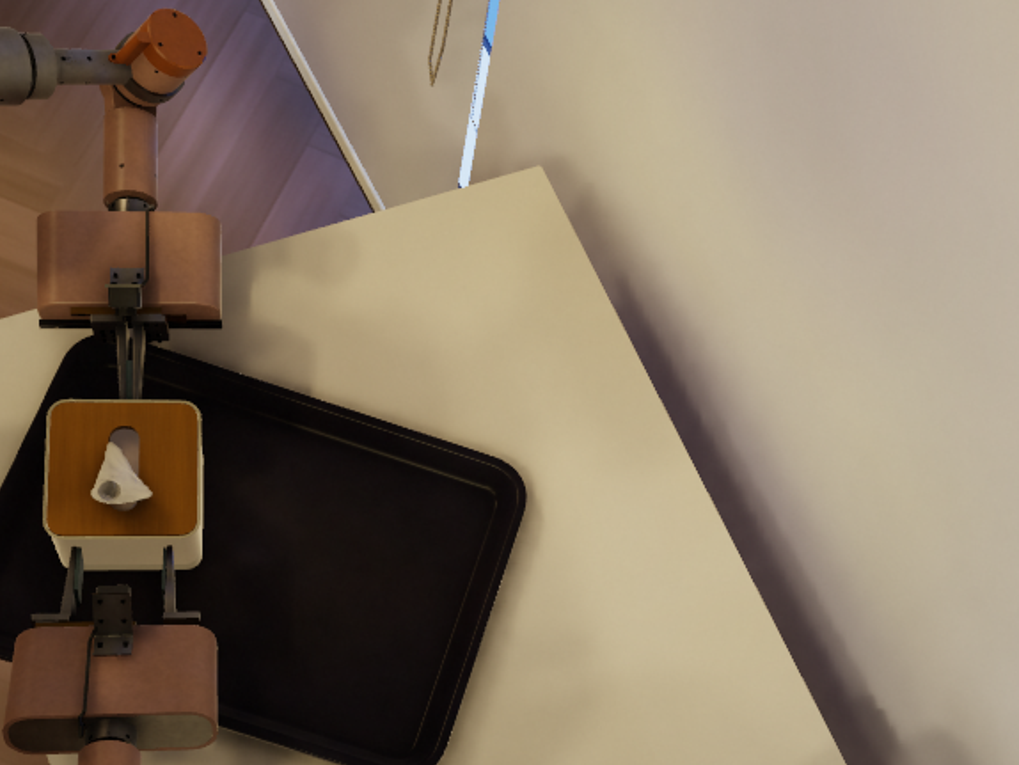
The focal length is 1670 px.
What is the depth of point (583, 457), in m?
1.490
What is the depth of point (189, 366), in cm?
143.3
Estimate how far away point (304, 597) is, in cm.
139.2
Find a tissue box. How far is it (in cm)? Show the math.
Pixel: (116, 503)
Opposite edges: (122, 399), (122, 569)
Span in pixels = 569 - 399 = 170 px
True span ≈ 13.7 cm
Depth = focal length * true span / span in pixels = 1670 * 13.7 / 170 = 134.6 cm
